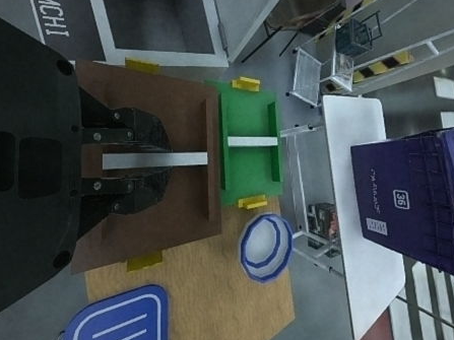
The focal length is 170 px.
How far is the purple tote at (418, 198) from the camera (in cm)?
65.4
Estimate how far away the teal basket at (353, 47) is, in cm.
136.9
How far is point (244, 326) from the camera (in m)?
0.341
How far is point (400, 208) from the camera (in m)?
0.702
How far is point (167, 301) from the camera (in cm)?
27.4
